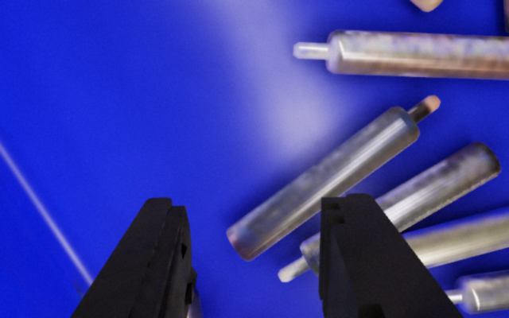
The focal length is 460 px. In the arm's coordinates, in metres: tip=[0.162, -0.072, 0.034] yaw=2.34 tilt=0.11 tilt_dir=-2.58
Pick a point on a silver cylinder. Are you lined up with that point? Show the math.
Silver cylinder: pixel (448, 177)
Going straight down, the gripper lands at: (250, 157)
Error right in the picture ≈ 0.052 m
Error up in the picture ≈ -0.006 m
Picture right, in the arm's axes = (cos(yaw), sin(yaw)) = (cos(2.34), sin(2.34)) = (-0.696, 0.718)
Picture up, in the arm's axes = (-sin(yaw), cos(yaw)) = (-0.718, -0.696)
Move = error right × picture right + error up × picture up = 0.052 × (-0.696, 0.718) + (-0.006) × (-0.718, -0.696) = (-0.032, 0.042) m
New position = tip + move = (0.162, -0.072) + (-0.032, 0.042) = (0.130, -0.030) m
Distance to move = √((-0.032)² + 0.042²) = 0.053 m
Lined up (within 0.02 m)? 0.053 ≥ 0.02, so no
